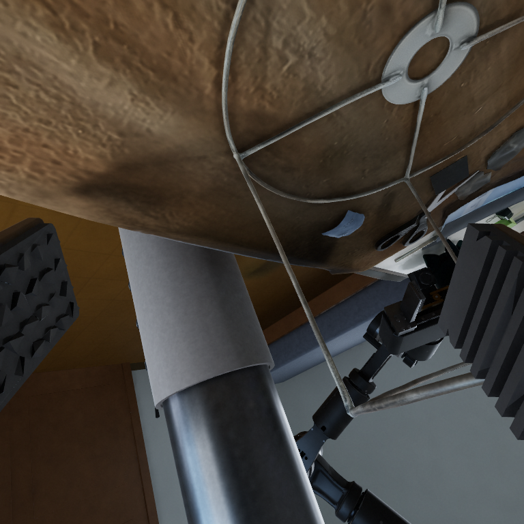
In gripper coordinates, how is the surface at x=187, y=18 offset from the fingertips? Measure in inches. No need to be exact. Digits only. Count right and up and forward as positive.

[-2, 3, 6]

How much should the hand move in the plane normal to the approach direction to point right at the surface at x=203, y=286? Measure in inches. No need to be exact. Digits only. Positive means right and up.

[-4, -9]

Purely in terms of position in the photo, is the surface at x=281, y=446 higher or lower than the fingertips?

lower

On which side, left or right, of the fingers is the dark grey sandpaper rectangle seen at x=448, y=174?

right

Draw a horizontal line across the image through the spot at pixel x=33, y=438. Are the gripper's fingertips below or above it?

above

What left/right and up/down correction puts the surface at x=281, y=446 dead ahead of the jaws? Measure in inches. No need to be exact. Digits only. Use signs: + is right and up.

[1, -14]

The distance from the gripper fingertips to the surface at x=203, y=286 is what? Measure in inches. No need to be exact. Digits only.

16

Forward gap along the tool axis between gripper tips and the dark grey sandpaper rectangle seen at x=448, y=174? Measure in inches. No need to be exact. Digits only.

15

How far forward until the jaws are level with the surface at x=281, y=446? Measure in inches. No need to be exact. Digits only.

8

